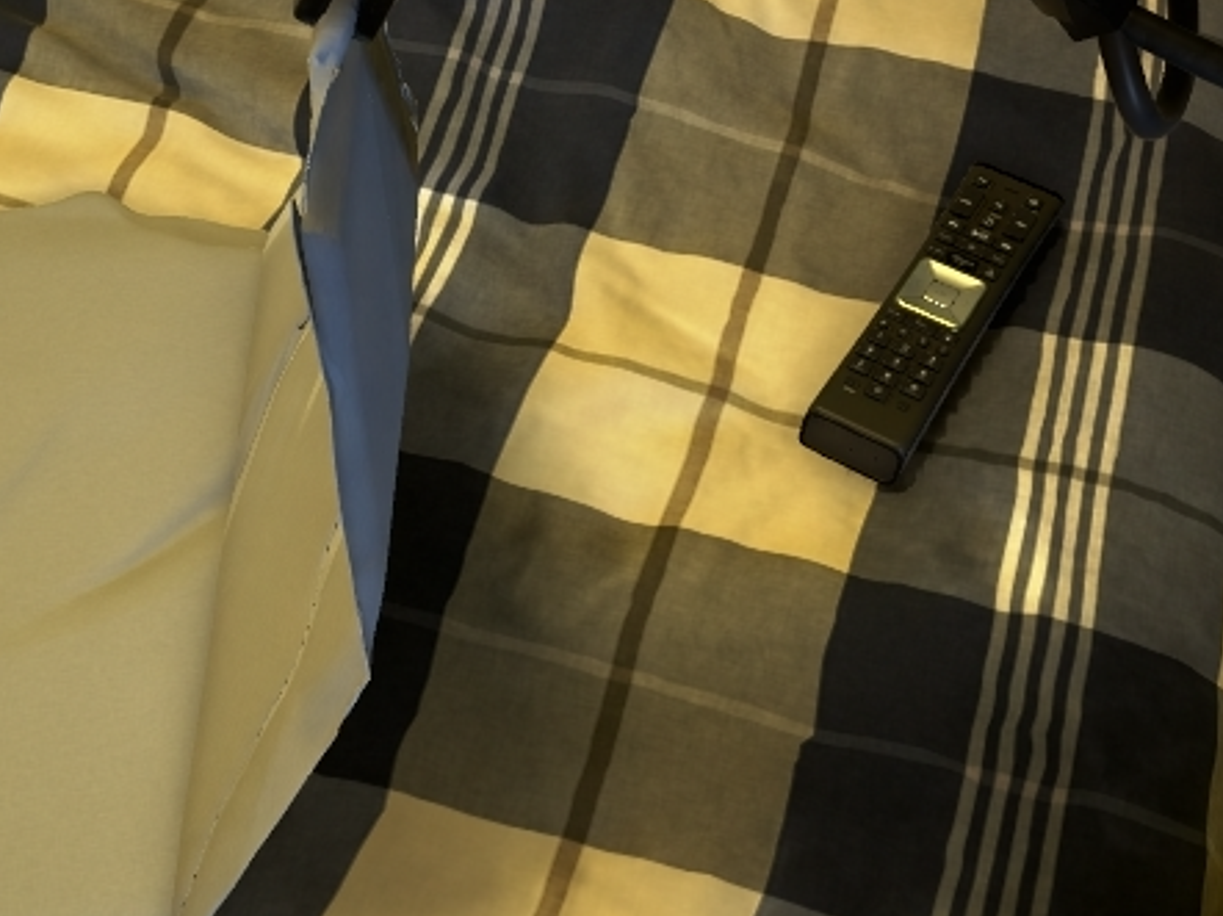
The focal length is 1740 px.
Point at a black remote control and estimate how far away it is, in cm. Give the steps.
Position in the image: (975, 244)
Endpoints: (888, 293), (973, 345)
Apparent size = √((973 − 888)² + (345 − 293)²) = 100 px
Real size ≈ 4.5 cm
Distance from the camera = focal length × real size / apparent size = 1740 × 4.5 / 100 = 78.3 cm
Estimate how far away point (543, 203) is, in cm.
83.3
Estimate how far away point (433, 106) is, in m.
0.85
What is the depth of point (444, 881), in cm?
63.6
